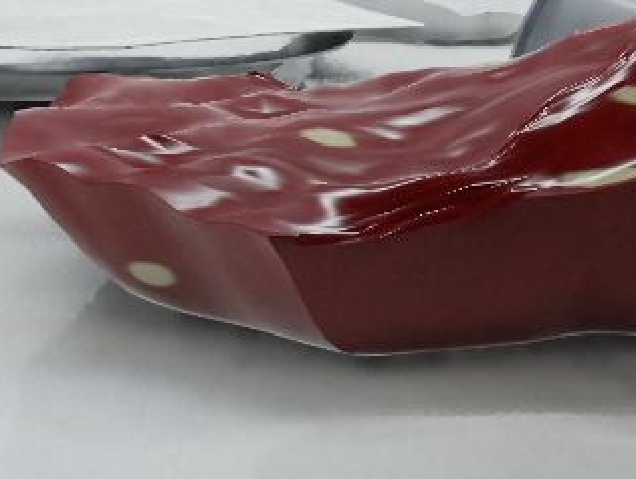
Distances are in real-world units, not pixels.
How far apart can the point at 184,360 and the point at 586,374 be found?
0.061 meters

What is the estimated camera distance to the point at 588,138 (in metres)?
0.249

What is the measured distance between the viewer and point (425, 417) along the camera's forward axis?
0.718 feet

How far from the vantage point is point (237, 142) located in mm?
255

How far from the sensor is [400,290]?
23.4 cm

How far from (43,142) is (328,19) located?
25.1cm

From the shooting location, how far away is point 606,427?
0.716 ft

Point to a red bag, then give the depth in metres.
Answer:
[552, 168], 0.244 metres

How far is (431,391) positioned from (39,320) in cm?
6.7

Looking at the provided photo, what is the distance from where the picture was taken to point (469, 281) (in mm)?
238

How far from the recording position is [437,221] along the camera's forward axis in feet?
0.762

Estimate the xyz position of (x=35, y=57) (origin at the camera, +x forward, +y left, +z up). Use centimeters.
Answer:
(53.7, 9.8, 6.3)

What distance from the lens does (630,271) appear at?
247 mm

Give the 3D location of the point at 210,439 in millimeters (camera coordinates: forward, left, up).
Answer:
(207, 14, -27)
